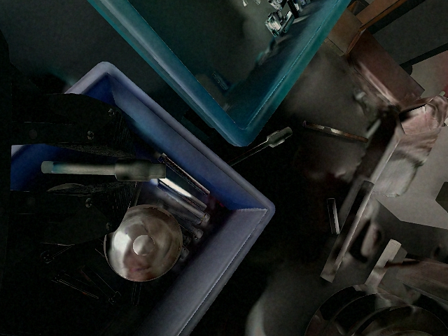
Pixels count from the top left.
If I wanted my jaws lined up with the machine, how far would I slide sideways?
Options: 336 millimeters right | 336 millimeters left
Answer: 336 millimeters right
lateral/vertical alignment correction for the long metal rod at 347,229
Options: 228 millimeters left / 78 millimeters down | 228 millimeters left / 78 millimeters up | 228 millimeters right / 78 millimeters down | 228 millimeters right / 78 millimeters up
Answer: 228 millimeters right / 78 millimeters down
Along the tool's pointing axis, how far past the tip is the loose handwheel?
Options: 10 millimeters | 20 millimeters | 39 millimeters
Answer: 39 millimeters
Compute the distance from the fingertips to the long bolt at 80,284.
Options: 249 millimeters | 75 millimeters | 136 millimeters
Answer: 136 millimeters
